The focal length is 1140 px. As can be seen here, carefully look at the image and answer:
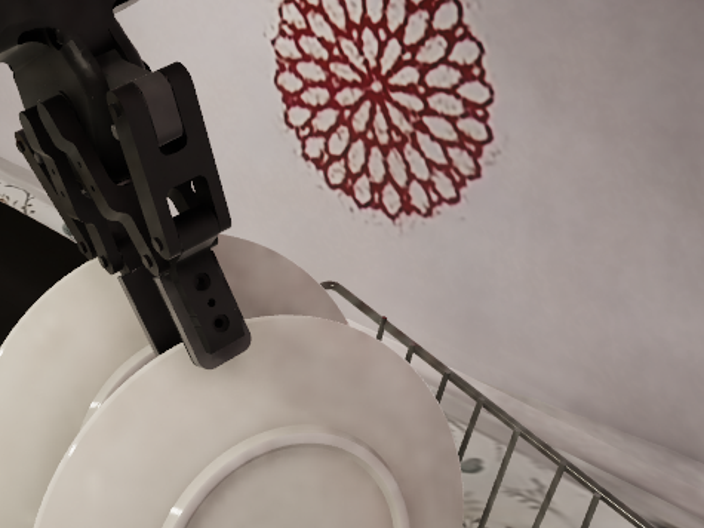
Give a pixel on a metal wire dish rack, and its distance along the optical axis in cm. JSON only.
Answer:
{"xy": [577, 472], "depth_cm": 46.8}

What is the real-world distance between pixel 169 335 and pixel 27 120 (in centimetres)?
9.5

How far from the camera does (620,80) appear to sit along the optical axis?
0.584 metres

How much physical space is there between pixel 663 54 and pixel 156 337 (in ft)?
0.963

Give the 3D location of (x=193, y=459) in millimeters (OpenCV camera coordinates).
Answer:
(-58, 72, 416)

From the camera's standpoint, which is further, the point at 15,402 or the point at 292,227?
the point at 292,227

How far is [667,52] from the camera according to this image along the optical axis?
0.561 m

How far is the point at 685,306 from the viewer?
0.611 metres

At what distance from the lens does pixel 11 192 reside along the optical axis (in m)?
0.908

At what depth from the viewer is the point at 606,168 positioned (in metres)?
0.610

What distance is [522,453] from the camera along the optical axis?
2.146 feet

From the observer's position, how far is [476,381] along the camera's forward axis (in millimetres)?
731

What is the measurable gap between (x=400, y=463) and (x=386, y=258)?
0.292 metres

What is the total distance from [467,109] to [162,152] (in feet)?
1.088

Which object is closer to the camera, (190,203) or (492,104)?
(190,203)

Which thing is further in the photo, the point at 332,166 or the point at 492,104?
the point at 332,166

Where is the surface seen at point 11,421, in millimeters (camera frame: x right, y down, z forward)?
(-138, 64, 459)

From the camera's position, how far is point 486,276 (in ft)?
2.282
